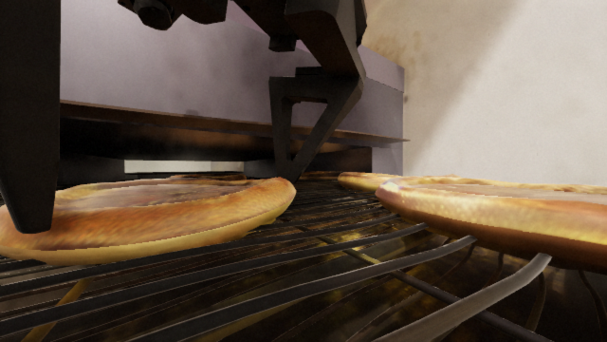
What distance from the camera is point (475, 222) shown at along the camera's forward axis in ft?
0.162

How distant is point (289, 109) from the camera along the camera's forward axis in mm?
140

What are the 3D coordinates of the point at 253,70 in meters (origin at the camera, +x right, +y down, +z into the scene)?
(-0.056, -0.113, 0.205)

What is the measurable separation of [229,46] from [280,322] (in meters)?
0.238

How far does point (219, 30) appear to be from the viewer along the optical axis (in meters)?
0.185

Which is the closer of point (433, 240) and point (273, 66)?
point (433, 240)

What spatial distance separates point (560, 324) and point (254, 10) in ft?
0.722

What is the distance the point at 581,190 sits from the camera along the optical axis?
8.5 cm

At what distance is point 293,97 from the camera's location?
0.128 meters

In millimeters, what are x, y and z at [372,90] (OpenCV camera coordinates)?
(123, -143, 322)

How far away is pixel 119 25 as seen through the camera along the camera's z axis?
0.145 metres

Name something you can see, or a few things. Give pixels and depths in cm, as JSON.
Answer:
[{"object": "round meat pastry", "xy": [523, 226], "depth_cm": 4.2}]

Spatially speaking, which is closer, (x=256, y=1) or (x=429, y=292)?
(x=429, y=292)

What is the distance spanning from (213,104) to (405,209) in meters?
0.191

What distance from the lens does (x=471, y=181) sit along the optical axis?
0.117 metres

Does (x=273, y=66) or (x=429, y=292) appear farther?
(x=273, y=66)

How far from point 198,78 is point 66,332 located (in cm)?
18.7

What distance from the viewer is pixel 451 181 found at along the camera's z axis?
0.121 m
